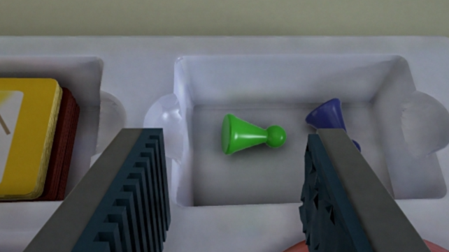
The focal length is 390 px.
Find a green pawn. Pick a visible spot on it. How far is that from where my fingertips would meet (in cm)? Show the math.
Where the fingertips would meet: at (233, 177), depth ≈ 8.9 cm
Green pawn: at (237, 133), depth ≈ 15.3 cm
Forward = object depth − fingertip depth = 15.3 − 8.9 = 6.4 cm
Right of the fingertips ≈ 0.1 cm
Down from the fingertips ≈ -1.2 cm
Distance = √(forward² + right² + down²) = √(6.4² + 0.1² + (-1.2)²) = 6.5 cm
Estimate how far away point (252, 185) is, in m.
0.16
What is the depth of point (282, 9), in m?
0.21
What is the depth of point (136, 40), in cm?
15.6
